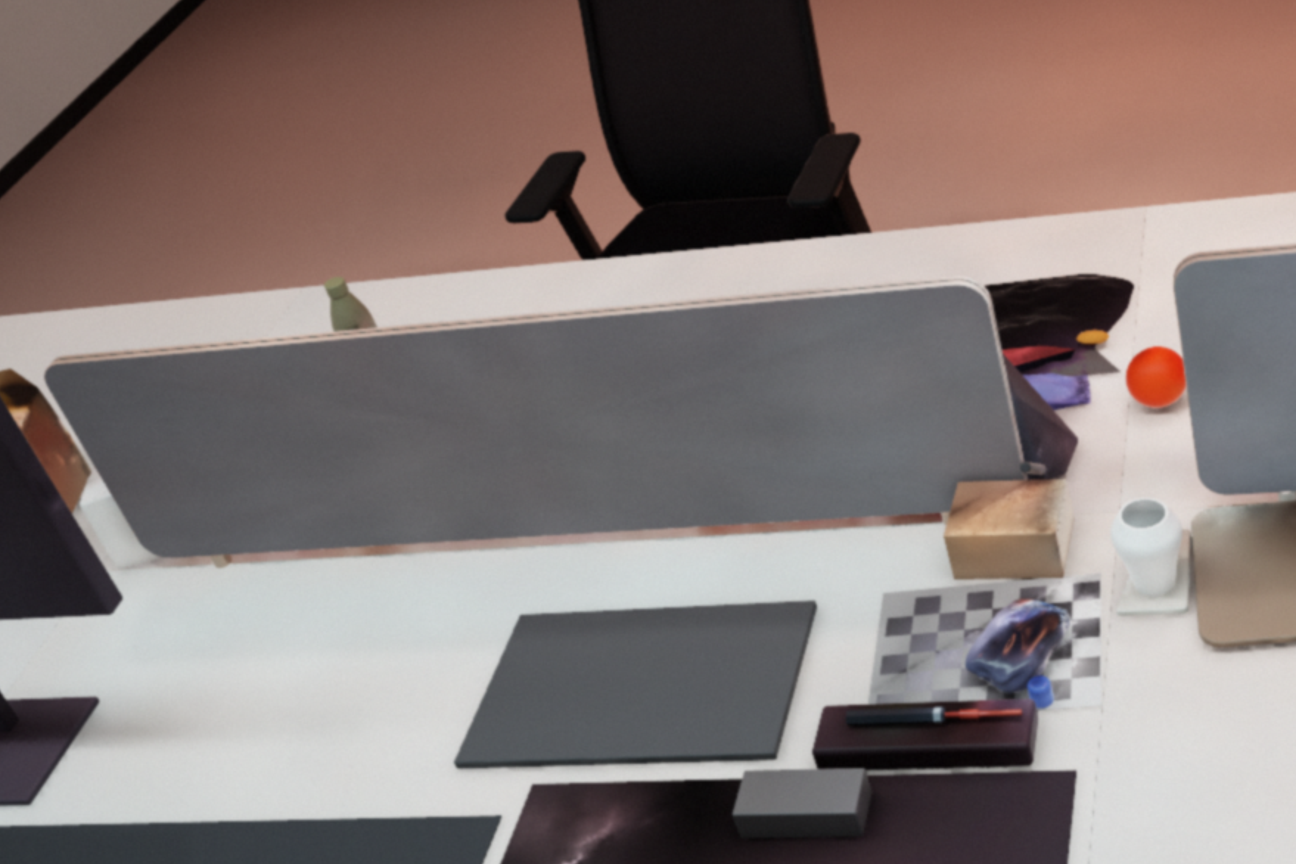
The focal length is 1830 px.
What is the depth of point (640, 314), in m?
2.084
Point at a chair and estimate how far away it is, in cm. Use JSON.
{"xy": [721, 133], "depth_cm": 358.0}
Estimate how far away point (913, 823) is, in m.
1.844
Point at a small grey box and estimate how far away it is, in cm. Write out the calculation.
Location: (777, 796)
Edges: (735, 804), (869, 802)
Span in the image = √((869 − 735)² + (804 − 802)²) = 134 px
Physical span ≈ 13.6 cm
Depth = focal length × physical span / span in the image = 1830 × 13.6 / 134 = 185.7 cm
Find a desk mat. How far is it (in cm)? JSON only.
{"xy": [466, 841], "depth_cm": 194.7}
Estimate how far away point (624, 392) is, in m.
2.159
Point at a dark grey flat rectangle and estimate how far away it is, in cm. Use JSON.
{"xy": [625, 659], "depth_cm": 211.5}
